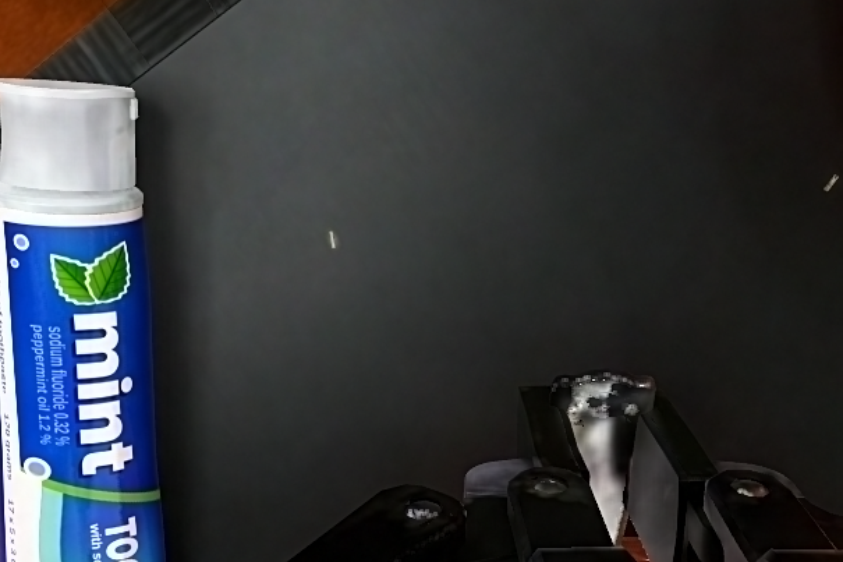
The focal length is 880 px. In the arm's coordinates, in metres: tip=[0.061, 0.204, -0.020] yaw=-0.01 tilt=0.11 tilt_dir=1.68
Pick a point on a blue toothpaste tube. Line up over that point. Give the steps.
Blue toothpaste tube: at (84, 446)
Where the gripper would land: (543, 353)
Gap right in the image ≈ -0.111 m
Gap up in the image ≈ -0.013 m
Image right, in the arm's axes = (cos(yaw), sin(yaw)) = (cos(-0.01), sin(-0.01)) = (1.000, -0.010)
Image up, in the arm's axes = (-sin(yaw), cos(yaw)) = (0.010, 1.000)
Move = gap right × image right + gap up × image up = -0.111 × (1.000, -0.010) + (-0.013) × (0.010, 1.000) = (-0.111, -0.012) m
New position = tip + move = (0.061, 0.204) + (-0.111, -0.012) = (-0.050, 0.192) m
Distance to move = √((-0.111)² + (-0.012)²) = 0.112 m
Lined up to begin with (within 0.02 m)? 0.112 ≥ 0.02, so no
